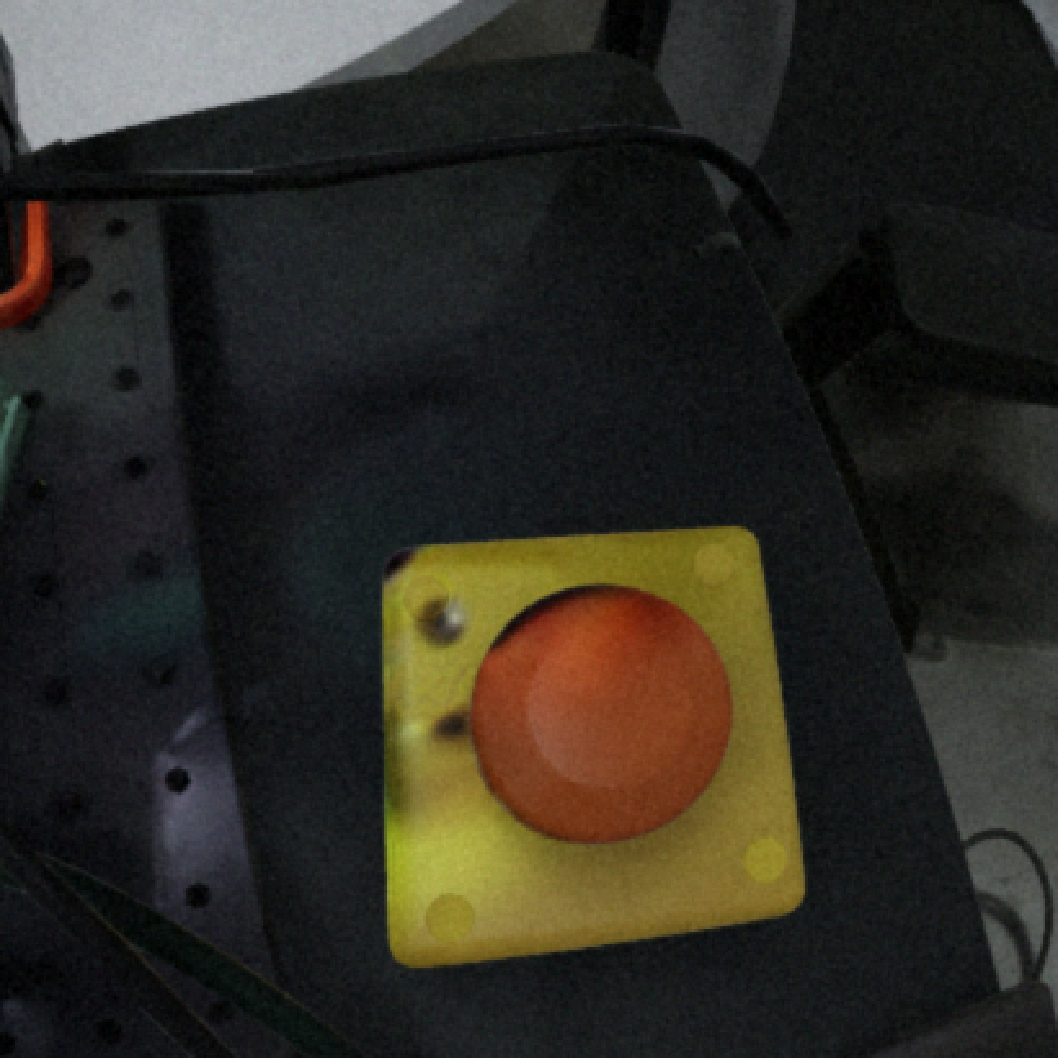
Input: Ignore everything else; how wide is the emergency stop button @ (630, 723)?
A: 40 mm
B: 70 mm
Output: B
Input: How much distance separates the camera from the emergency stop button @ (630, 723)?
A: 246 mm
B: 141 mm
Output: B
